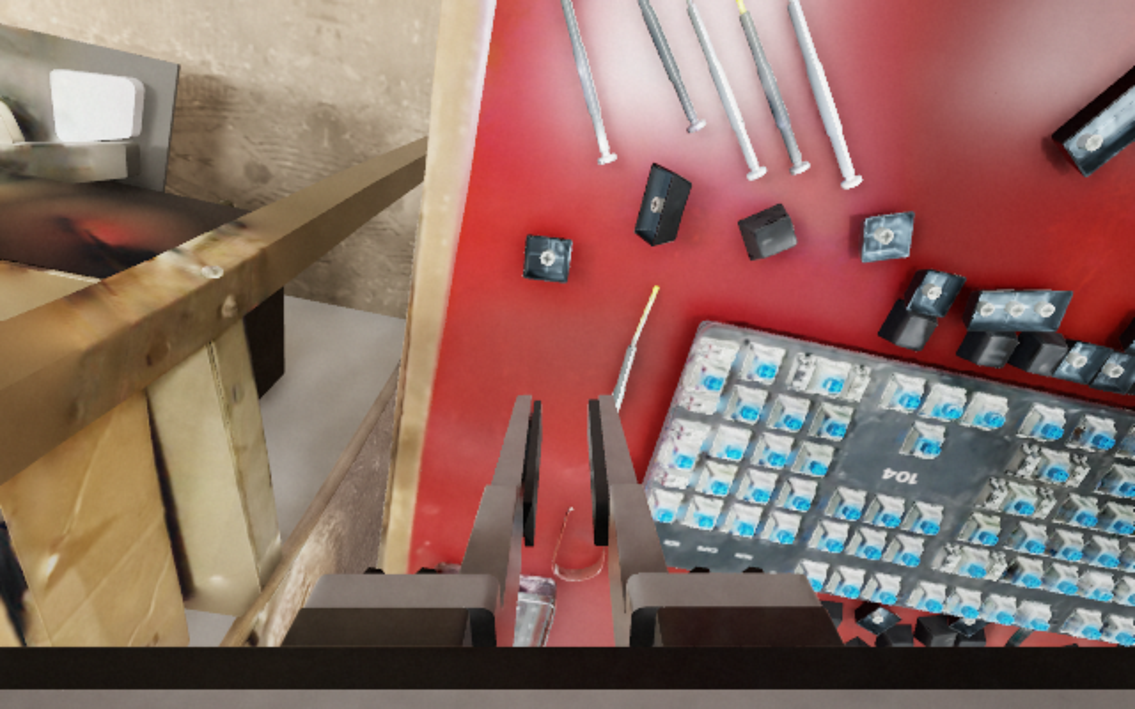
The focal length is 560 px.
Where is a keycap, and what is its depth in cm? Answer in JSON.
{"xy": [775, 236], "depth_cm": 21.4}
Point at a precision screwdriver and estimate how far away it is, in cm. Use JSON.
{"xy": [630, 350], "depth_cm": 24.3}
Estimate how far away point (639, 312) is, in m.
0.24
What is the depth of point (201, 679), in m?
0.06
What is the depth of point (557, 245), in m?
0.22
